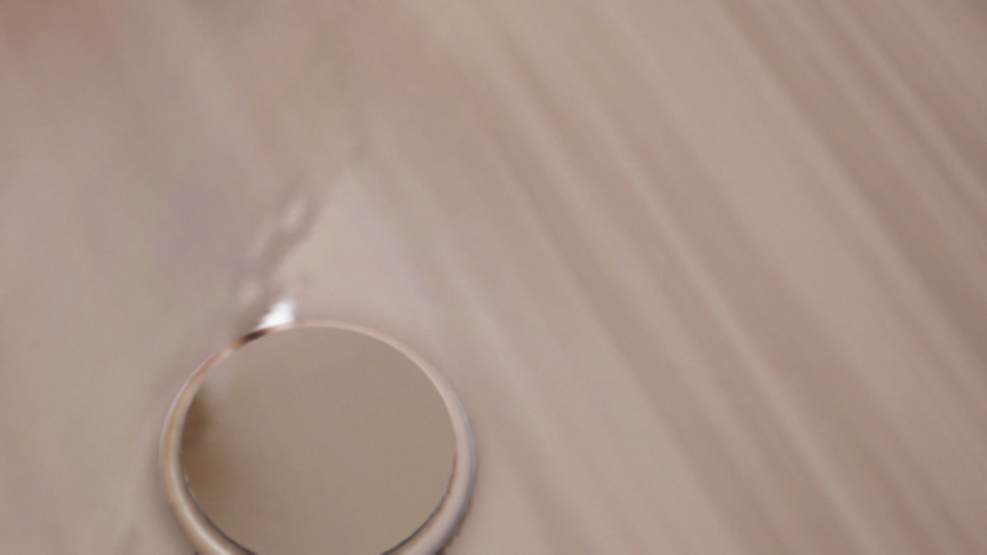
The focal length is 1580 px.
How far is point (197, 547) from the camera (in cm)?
23.1
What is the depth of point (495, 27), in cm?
30.0
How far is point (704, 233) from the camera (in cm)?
27.8
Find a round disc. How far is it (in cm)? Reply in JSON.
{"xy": [231, 464], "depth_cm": 23.5}
